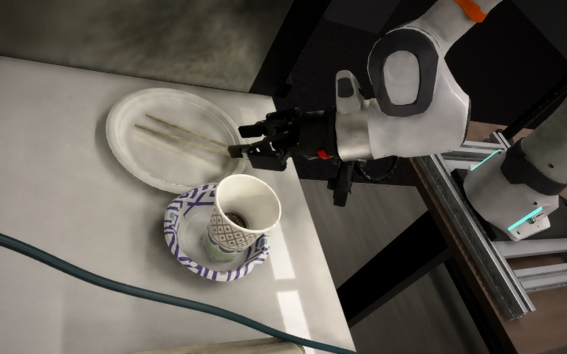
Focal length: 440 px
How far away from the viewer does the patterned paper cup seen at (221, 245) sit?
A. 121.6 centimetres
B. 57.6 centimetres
B
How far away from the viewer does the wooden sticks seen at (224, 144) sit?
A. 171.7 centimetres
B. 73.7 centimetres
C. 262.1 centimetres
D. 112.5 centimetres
B
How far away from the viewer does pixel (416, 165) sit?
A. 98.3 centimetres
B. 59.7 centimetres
A
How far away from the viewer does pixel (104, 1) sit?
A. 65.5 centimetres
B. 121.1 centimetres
A
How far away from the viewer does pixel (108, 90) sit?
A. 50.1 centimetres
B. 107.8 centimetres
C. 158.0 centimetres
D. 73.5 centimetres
D
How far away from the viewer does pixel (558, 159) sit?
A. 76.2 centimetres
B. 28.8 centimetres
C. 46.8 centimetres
A
